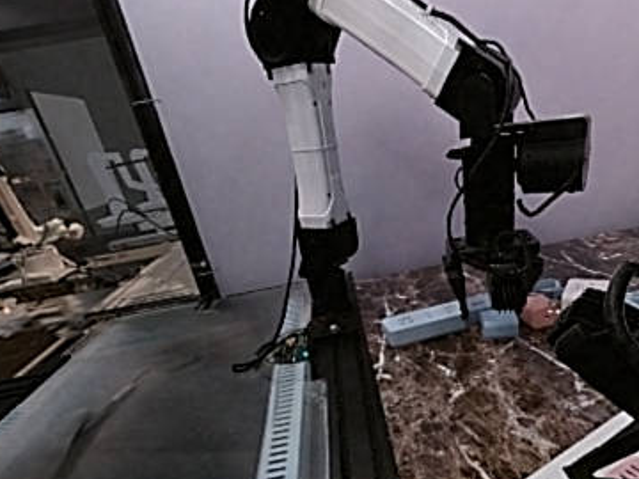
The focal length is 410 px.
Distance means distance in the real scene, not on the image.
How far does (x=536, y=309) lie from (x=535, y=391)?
0.473 feet

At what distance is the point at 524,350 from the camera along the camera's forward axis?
452 mm

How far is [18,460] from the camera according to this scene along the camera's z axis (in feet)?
1.50

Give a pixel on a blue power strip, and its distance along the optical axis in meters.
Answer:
(446, 320), 0.522 meters

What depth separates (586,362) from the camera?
129 mm

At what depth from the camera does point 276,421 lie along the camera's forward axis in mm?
418

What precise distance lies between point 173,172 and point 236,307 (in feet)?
0.86

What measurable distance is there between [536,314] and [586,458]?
33.6 centimetres

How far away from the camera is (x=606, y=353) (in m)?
0.12

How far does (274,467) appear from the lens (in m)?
0.35

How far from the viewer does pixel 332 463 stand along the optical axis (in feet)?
1.11

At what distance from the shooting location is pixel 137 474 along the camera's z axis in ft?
1.26

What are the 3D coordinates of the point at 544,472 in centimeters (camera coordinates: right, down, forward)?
(16.3, 17.1, 24.3)

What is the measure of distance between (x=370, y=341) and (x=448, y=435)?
22.6 cm

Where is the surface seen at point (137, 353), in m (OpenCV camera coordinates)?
(-0.285, 0.207, 0.681)
